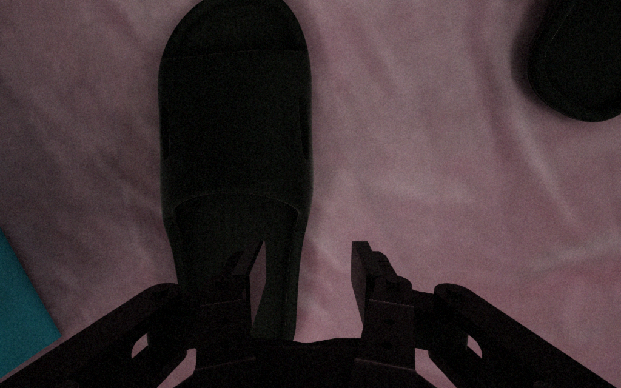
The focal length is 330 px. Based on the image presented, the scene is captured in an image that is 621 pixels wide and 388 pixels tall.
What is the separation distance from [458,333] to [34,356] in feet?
1.12

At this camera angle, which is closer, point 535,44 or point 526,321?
point 535,44

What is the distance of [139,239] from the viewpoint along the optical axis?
26.4 cm

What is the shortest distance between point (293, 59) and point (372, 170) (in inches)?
3.97

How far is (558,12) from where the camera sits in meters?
0.22

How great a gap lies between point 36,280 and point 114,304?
0.213ft

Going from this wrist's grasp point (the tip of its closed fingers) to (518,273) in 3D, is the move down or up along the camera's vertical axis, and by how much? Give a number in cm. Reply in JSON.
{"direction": "down", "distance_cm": 3.2}

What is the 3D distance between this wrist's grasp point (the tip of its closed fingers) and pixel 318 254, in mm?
115

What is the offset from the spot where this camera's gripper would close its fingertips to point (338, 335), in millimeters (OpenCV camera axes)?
(24, 86, 124)

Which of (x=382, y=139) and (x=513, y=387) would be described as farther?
(x=382, y=139)

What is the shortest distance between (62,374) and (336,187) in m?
0.21

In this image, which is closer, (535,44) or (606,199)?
(535,44)

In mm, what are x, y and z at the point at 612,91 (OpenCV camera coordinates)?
(220, -74, 240)

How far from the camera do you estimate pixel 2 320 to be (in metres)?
0.24

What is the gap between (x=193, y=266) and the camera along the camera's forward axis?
0.838 feet

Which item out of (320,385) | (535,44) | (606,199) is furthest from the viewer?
(606,199)

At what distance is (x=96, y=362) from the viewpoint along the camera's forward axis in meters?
0.08

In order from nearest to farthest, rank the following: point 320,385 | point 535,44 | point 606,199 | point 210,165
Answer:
1. point 320,385
2. point 210,165
3. point 535,44
4. point 606,199

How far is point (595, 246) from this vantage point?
0.27 metres

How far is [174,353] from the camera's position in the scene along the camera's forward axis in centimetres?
10.6

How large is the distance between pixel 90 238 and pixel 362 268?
0.788 feet

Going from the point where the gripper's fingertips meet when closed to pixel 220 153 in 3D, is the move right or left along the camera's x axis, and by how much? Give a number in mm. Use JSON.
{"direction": "left", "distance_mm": 50}

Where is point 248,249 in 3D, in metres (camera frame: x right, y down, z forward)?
(-0.027, 0.024, 0.142)

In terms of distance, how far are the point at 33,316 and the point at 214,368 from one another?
11.22 inches

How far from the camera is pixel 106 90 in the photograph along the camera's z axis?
247 mm

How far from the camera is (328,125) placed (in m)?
0.25

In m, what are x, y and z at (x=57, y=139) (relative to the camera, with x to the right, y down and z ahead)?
(-0.194, -0.042, 0.253)
